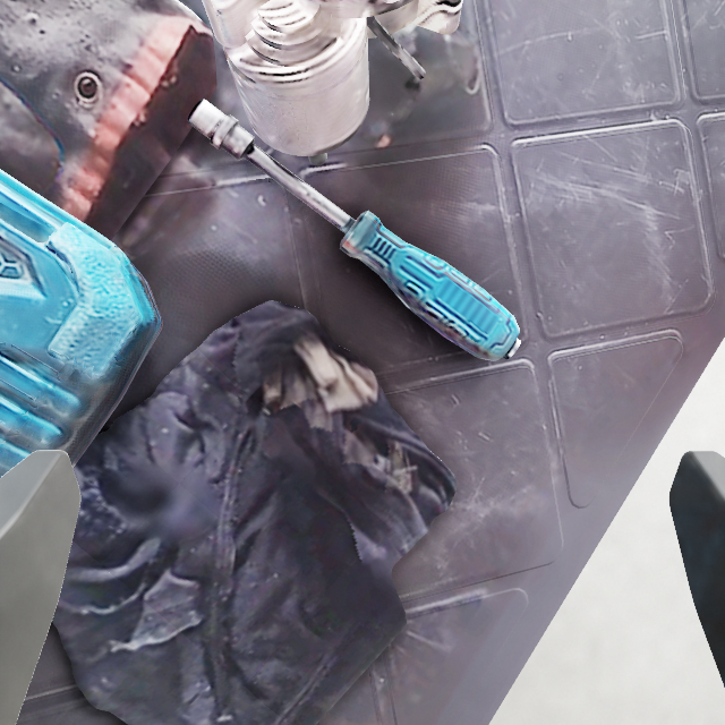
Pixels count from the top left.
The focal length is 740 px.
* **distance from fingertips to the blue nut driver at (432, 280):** 21.5 centimeters
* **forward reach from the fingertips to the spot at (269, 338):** 18.0 centimeters
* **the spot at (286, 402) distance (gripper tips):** 20.4 centimeters
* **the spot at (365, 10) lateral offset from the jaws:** 0.1 centimeters left
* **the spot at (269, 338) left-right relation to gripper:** left
